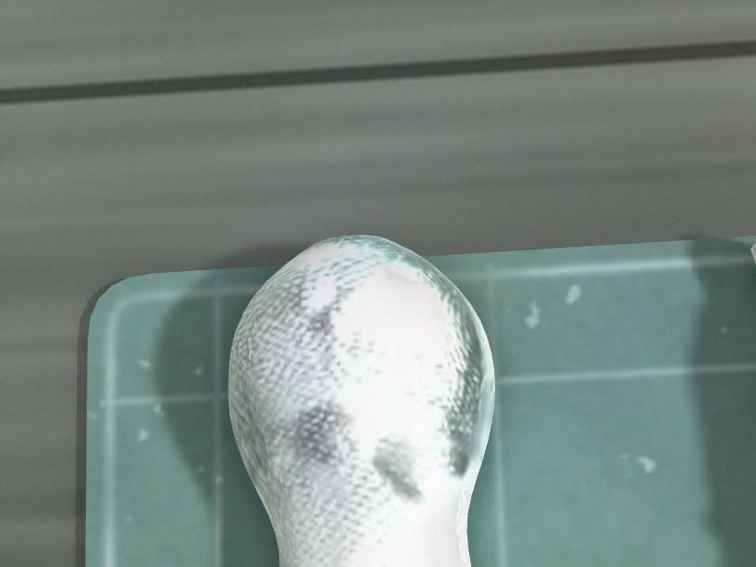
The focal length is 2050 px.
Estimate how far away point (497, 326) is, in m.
0.367
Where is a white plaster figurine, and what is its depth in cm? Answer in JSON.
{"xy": [372, 355], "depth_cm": 33.4}
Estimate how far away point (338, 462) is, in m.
0.333
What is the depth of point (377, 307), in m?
0.337
